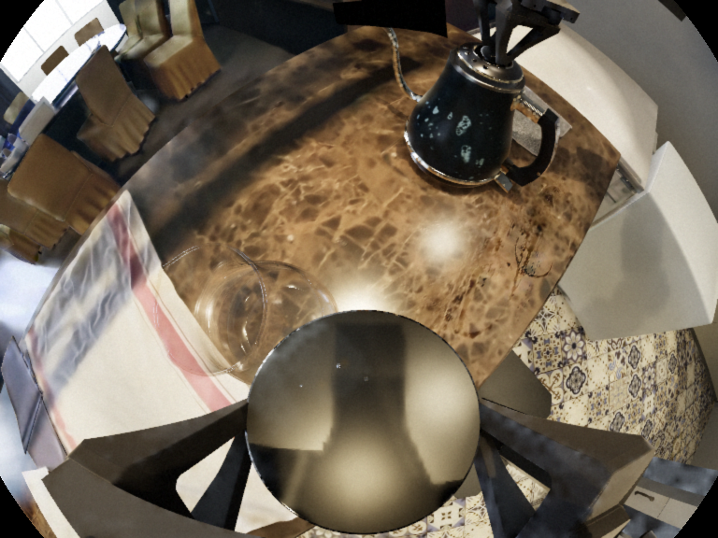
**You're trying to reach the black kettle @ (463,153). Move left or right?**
Right

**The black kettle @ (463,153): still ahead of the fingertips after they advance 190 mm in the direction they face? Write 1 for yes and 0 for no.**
1

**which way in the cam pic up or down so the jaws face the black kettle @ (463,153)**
Up

